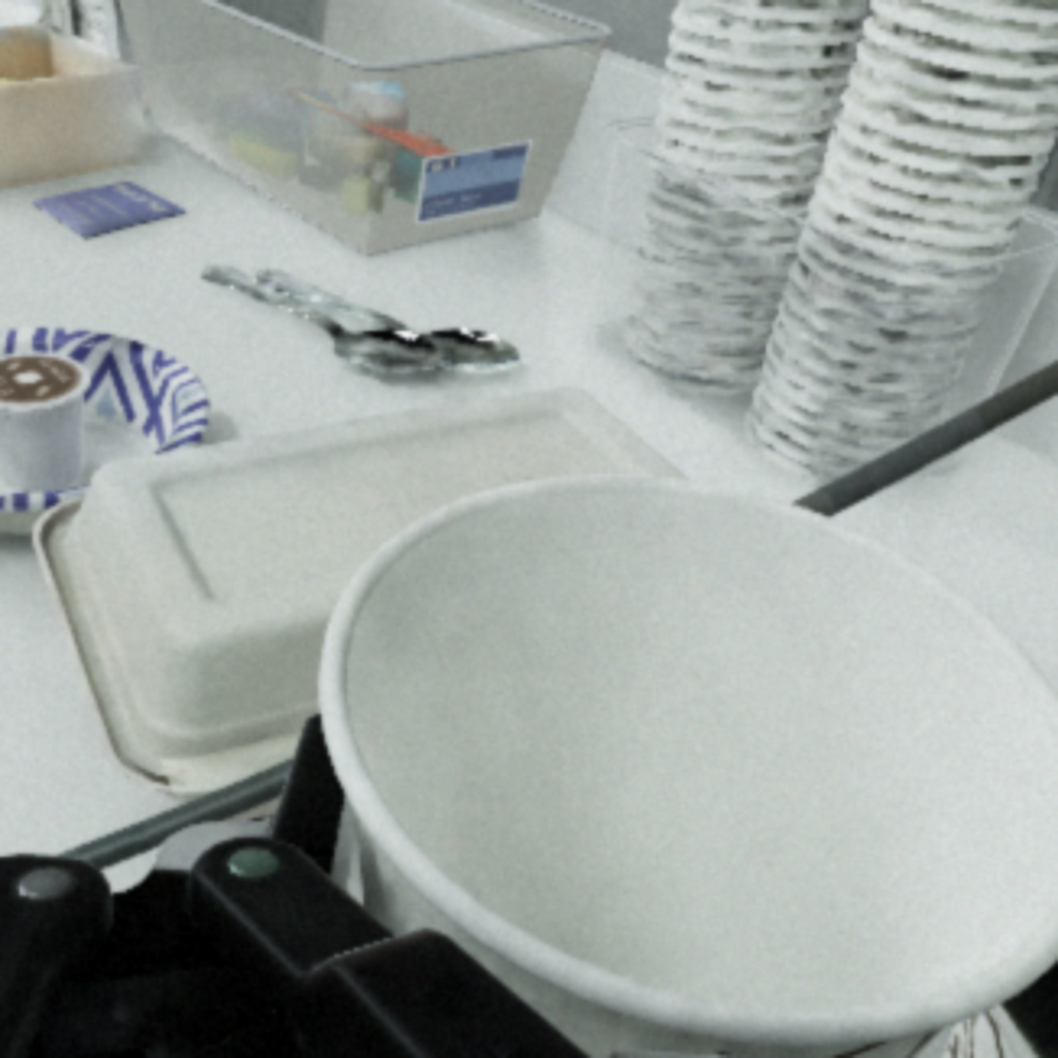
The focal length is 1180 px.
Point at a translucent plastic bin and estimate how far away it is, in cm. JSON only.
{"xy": [365, 170], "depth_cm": 69.1}
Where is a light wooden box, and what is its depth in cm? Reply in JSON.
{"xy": [1, 144], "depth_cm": 76.5}
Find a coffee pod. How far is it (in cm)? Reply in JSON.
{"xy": [27, 423], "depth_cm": 48.3}
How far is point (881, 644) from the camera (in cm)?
16.1
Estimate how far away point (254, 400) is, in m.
0.59
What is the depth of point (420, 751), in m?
0.17
